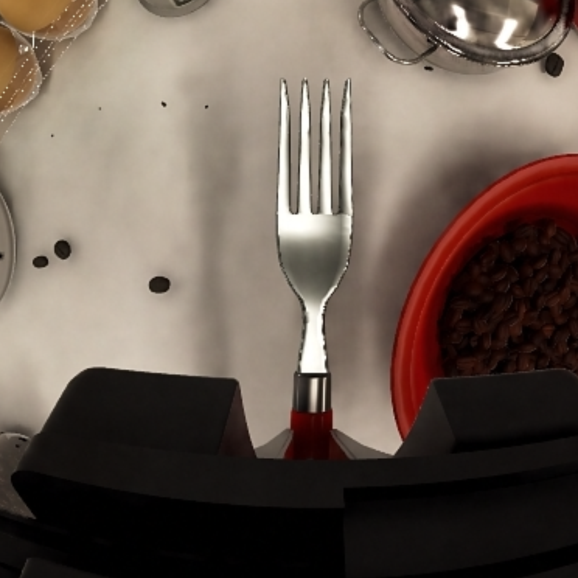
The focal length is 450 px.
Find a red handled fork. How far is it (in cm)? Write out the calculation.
Pixel: (325, 246)
Edges: (281, 268), (347, 268)
Span in the image = 347 − 281 = 66 px
Physical span ≈ 2.1 cm
Distance = focal length × physical span / span in the image = 450 × 2.1 / 66 = 14.3 cm
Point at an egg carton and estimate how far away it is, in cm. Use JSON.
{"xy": [0, 6], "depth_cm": 13.9}
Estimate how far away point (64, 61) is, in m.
0.208
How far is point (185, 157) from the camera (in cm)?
21.1
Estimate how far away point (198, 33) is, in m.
0.206
